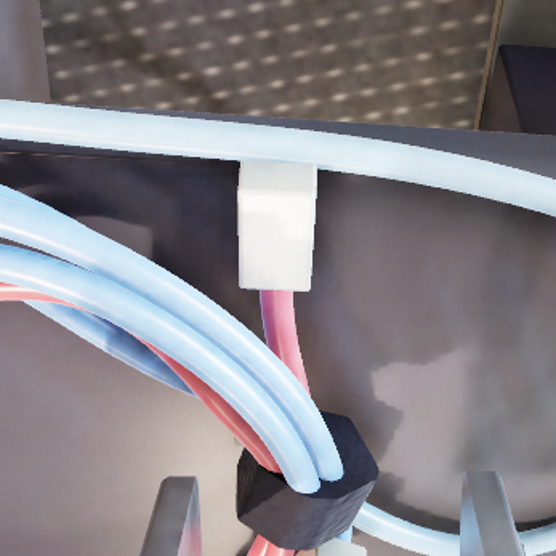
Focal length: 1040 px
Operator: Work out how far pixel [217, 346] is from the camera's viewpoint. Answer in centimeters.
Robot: roughly 16.5 centimeters
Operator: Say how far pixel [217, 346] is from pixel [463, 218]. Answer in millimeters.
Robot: roughly 47 millimeters
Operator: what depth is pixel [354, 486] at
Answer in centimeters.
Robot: roughly 18.9 centimeters
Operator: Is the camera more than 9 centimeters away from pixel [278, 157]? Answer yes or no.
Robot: yes
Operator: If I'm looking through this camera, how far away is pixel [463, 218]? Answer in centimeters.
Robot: roughly 17.4 centimeters
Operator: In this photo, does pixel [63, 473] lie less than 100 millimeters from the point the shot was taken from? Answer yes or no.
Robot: no
